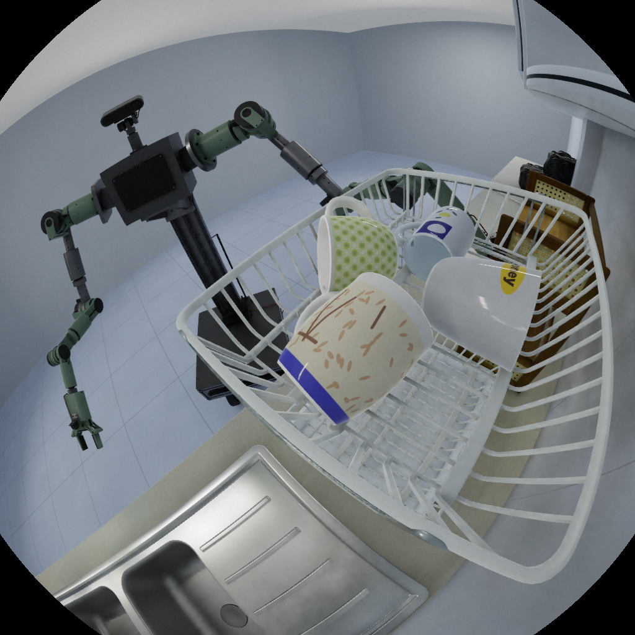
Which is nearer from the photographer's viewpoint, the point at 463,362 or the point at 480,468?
the point at 463,362

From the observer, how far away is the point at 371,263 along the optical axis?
229mm

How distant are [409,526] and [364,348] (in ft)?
0.326

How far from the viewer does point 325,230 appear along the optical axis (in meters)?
0.282

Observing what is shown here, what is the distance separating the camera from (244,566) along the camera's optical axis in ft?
1.152

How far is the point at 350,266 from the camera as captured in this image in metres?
0.228

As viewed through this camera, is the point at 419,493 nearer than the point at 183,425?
Yes

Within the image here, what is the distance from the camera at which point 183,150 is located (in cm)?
66.7

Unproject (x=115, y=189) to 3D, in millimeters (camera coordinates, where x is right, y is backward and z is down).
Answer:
(-672, -625, -425)

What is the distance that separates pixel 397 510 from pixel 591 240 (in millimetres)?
307

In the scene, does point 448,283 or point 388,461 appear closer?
point 388,461

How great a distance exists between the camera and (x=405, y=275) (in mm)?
288

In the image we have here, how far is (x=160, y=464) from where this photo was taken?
4.284 feet

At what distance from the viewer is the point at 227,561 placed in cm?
35.9

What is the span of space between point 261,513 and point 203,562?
19.3cm

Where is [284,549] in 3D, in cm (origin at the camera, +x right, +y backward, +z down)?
(-6.4, -37.7, 45.5)

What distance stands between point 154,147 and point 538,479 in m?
1.011
